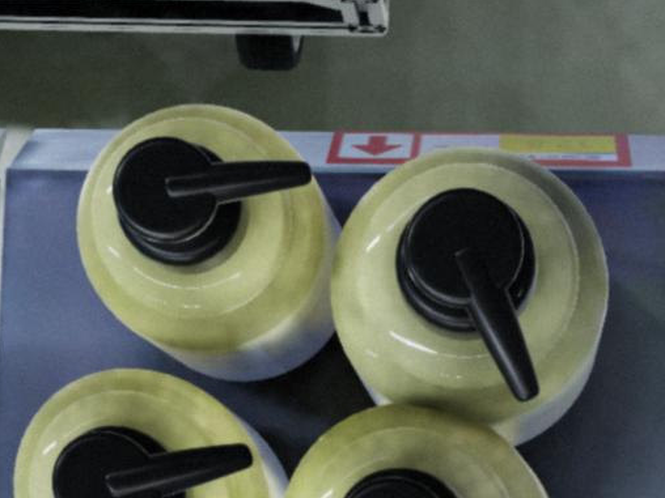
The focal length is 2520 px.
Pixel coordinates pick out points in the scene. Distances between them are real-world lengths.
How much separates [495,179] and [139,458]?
137 mm

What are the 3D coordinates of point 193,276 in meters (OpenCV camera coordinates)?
(-0.041, 0.008, 0.741)

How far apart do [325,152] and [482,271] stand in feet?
0.73

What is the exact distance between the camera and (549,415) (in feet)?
2.66

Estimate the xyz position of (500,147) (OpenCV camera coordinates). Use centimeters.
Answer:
(6.1, -3.7, 90.8)

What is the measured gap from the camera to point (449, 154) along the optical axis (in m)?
0.76

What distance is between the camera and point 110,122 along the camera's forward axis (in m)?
2.18

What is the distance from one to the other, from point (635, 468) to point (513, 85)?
4.320ft

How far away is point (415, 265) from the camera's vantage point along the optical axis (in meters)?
0.69

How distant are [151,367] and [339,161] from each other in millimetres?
99

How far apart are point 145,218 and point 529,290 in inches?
4.40

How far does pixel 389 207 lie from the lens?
74.2cm

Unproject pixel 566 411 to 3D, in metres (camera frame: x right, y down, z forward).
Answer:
(0.080, 0.055, 0.857)

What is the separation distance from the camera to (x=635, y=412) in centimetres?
86.9

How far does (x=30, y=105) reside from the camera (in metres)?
2.19

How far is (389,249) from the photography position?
2.422ft

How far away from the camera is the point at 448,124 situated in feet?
7.10

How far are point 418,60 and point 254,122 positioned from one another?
1.41 m

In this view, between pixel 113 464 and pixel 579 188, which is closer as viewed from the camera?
pixel 113 464
